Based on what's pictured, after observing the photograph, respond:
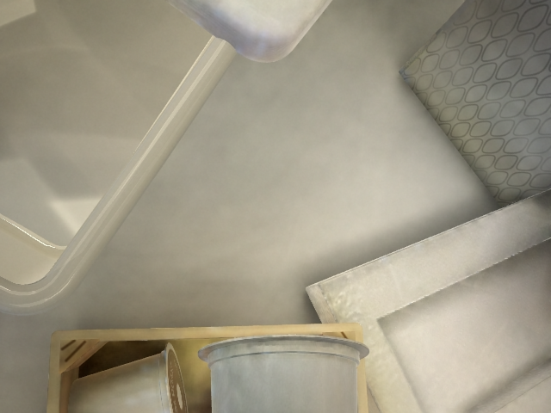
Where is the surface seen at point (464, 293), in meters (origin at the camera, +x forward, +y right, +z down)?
(0.314, 0.109, 0.051)

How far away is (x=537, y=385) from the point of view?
11.56 inches

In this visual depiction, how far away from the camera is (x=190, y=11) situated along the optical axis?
7.81 inches

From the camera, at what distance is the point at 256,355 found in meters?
0.141

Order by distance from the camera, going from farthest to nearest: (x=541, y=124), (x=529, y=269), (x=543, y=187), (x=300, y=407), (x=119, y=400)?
(x=529, y=269) → (x=543, y=187) → (x=541, y=124) → (x=119, y=400) → (x=300, y=407)

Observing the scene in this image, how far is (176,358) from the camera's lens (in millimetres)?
267

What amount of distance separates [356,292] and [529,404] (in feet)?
0.368

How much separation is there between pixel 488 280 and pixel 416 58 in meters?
0.140

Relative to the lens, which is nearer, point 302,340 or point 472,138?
point 302,340

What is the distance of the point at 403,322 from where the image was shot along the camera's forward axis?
30.2 cm

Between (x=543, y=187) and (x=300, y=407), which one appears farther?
(x=543, y=187)

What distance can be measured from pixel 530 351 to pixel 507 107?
0.141 m

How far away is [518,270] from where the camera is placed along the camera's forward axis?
32.5 cm

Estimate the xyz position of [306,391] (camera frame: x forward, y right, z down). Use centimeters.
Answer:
(13.7, 0.8, 4.7)

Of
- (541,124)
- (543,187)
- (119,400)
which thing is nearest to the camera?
(119,400)

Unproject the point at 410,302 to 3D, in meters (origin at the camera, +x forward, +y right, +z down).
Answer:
(0.289, 0.072, 0.051)

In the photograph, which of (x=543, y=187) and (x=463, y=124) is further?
(x=463, y=124)

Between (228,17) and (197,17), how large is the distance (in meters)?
0.014

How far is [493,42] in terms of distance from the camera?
0.277 metres

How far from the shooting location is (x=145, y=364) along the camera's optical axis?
243mm

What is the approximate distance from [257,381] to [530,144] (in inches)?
8.91

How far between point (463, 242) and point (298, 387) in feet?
0.641

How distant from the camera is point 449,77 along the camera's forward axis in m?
0.315
